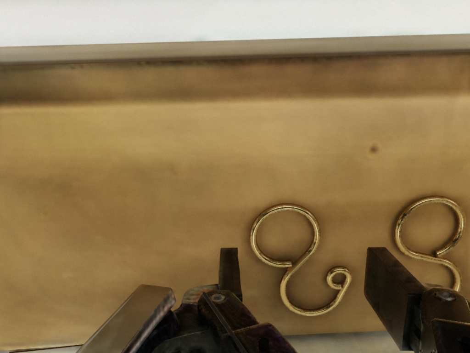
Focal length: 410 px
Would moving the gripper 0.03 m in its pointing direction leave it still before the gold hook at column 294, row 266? yes
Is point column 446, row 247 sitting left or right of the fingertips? right
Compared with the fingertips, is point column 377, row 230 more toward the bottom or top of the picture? top
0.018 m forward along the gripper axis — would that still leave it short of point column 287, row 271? yes
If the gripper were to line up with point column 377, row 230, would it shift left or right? right
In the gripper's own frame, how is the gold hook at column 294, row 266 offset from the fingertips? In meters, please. right by 0.005 m / down by 0.019 m / forward by 0.040 m
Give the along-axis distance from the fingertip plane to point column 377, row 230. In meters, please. 0.042 m
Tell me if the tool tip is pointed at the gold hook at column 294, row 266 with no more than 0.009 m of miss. no
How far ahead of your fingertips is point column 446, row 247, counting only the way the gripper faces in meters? 0.039 m
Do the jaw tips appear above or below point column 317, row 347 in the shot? above
